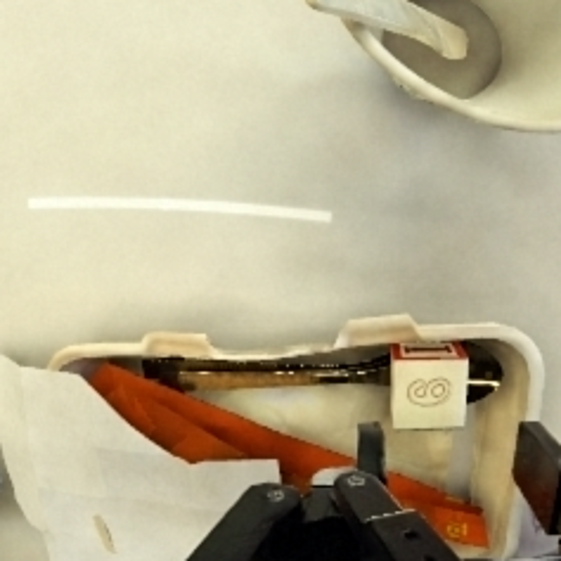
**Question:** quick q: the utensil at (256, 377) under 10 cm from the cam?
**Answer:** No.

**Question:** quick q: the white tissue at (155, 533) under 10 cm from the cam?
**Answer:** No.

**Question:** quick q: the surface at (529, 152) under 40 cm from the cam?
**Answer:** Yes.

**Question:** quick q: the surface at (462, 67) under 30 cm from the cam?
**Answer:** Yes.

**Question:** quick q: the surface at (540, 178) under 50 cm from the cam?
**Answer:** Yes.

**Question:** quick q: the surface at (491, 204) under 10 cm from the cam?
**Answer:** No.

